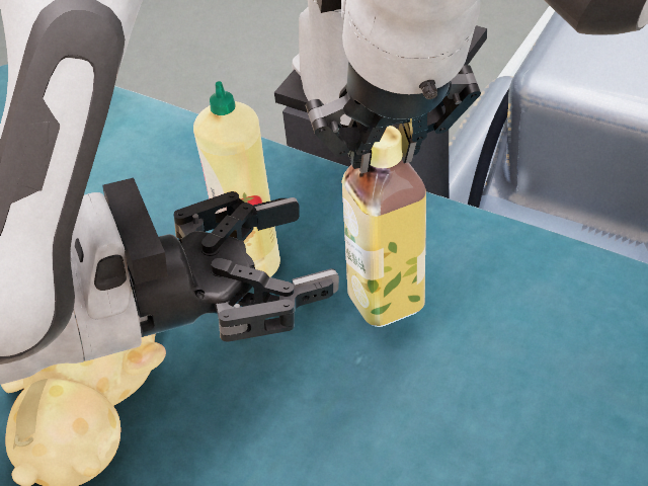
what is distance of the yellow drink bottle at <370, 214> to the camera
Use metres.
Answer: roughly 1.015 m
Say how far point <642, 483> is from the yellow drink bottle at <370, 214>. Use metres.
Answer: roughly 0.321 m
Camera distance of point <217, 242> (metres)?
Answer: roughly 1.005 m
depth of point <597, 459>
Use metres.
Answer: roughly 1.055 m
Which sits further from the lens, point <349, 291> or point <615, 188>?
Answer: point <615, 188>
